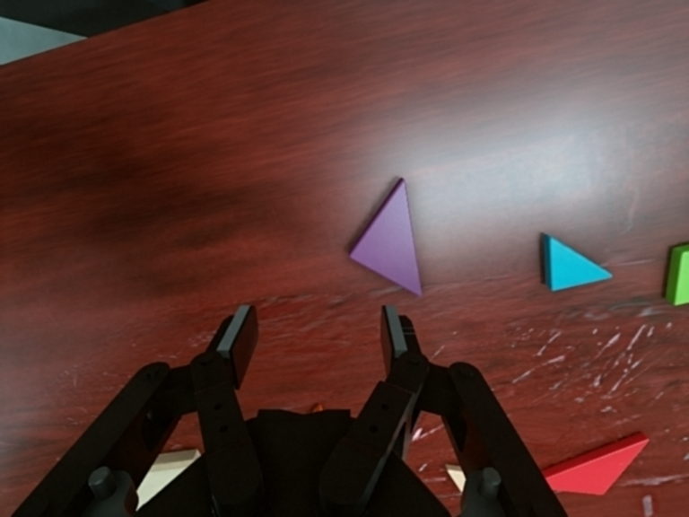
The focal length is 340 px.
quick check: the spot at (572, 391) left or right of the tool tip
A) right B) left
A
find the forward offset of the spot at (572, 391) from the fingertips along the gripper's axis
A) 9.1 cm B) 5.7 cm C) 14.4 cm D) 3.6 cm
A
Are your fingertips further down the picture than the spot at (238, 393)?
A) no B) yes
A
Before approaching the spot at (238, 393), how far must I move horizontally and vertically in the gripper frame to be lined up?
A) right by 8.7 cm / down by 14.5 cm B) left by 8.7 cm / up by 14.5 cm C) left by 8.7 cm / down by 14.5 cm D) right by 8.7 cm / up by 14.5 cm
C
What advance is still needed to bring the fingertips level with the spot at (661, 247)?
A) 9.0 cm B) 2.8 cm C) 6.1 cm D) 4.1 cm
A
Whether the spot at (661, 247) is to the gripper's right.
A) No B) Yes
B
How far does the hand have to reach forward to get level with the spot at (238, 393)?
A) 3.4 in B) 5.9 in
A
